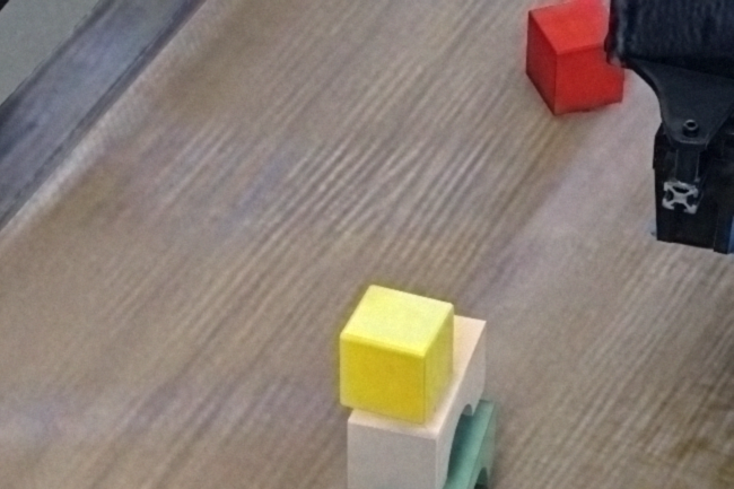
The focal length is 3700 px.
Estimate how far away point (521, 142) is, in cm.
140.4
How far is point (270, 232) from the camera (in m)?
1.37
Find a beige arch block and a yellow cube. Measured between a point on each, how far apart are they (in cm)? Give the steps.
Beige arch block: at (377, 439), depth: about 120.0 cm
Yellow cube: at (403, 329), depth: about 118.6 cm
Difference across the image: about 3.6 cm
Depth difference = 120.0 - 118.6 = 1.4 cm
Total distance = sqrt(difference across the image^2 + depth difference^2) = sqrt(3.6^2 + 1.4^2) = 3.9 cm
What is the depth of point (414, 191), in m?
1.38
